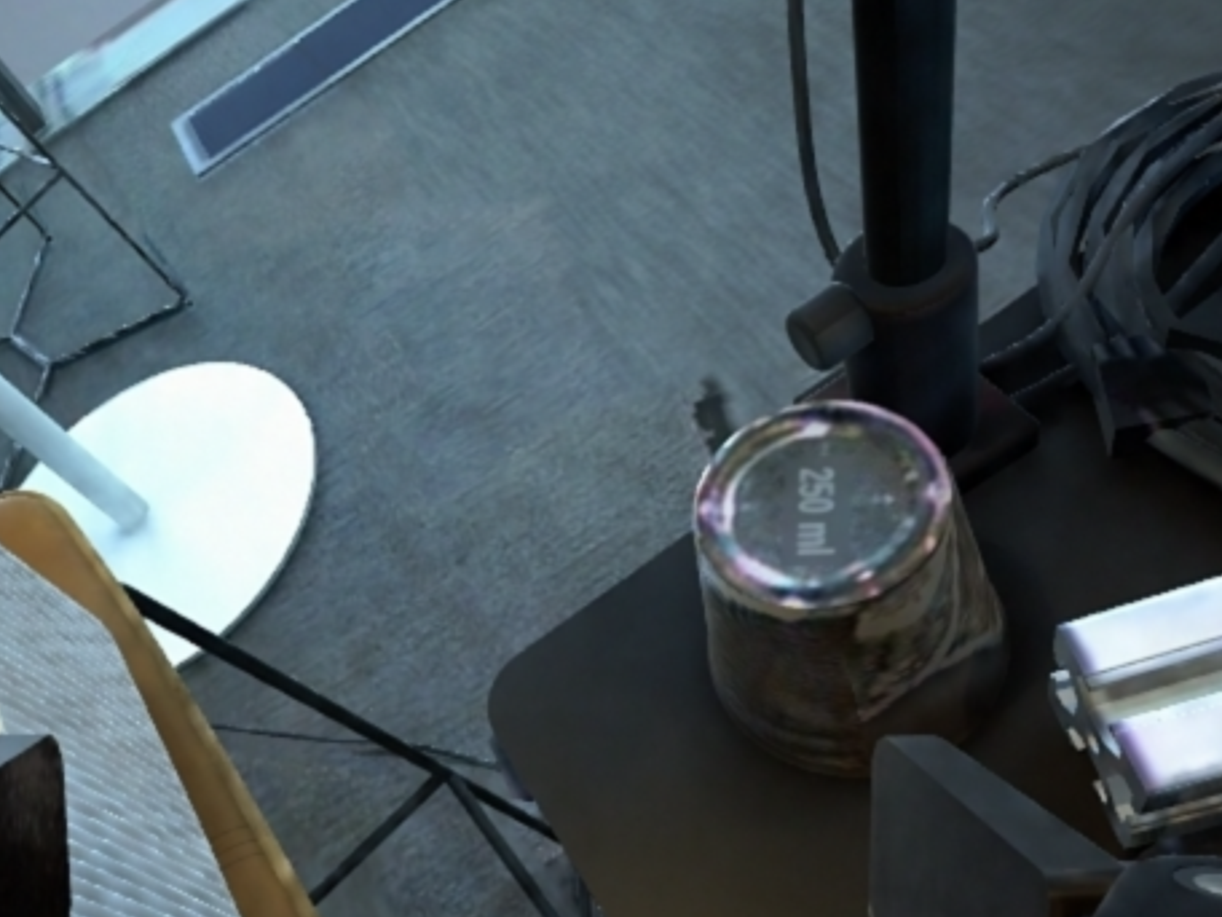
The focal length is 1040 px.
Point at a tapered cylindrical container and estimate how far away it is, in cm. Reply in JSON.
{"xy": [848, 639], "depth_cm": 22.1}
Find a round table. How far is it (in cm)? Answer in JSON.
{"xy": [191, 494], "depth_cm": 155.1}
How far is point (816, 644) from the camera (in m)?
0.22
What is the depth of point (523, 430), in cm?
138.5
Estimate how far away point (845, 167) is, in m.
1.41
